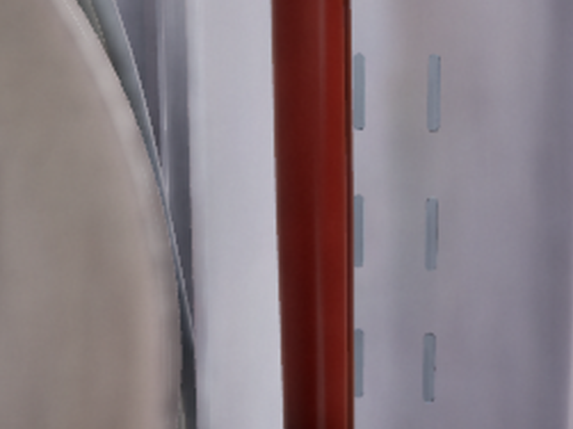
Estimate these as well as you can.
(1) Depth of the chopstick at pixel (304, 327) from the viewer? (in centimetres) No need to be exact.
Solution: Approximately 8 centimetres.
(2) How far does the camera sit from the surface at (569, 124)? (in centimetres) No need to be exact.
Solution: Estimated at 15 centimetres.
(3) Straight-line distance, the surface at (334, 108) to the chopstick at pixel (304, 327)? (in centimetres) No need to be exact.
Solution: About 2 centimetres, straight-line.
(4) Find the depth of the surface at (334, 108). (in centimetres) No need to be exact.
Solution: That's 8 centimetres.
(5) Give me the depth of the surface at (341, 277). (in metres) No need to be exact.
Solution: Somewhere near 0.08 metres.
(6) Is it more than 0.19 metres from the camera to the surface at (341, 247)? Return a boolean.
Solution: false
